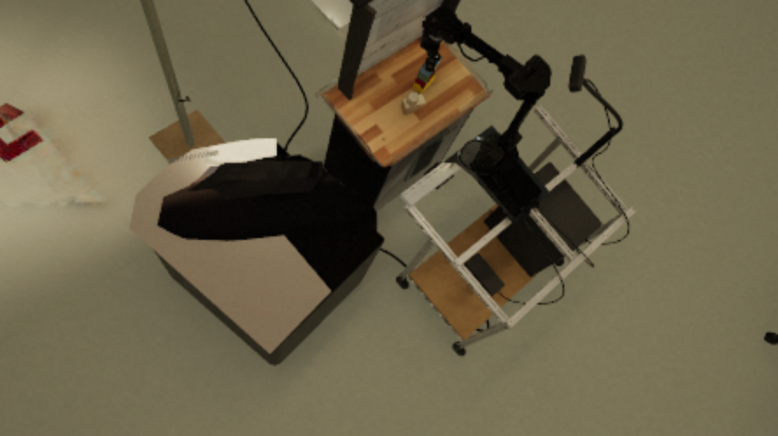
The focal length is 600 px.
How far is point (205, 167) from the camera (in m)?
1.494
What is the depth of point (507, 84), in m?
1.261
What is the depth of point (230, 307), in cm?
143.4
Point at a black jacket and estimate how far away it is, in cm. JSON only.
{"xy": [218, 191], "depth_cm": 146.3}
